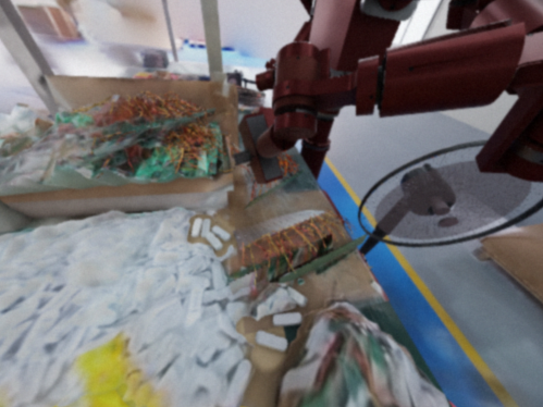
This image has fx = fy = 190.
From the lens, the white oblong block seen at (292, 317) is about 35.2 centimeters away.
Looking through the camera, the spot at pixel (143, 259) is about 38.2 centimeters away.
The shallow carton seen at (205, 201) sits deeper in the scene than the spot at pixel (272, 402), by 25.4 centimeters.
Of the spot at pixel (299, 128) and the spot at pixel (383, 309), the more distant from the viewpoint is the spot at pixel (383, 309).
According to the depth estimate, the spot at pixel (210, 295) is 36.1 centimeters from the camera.
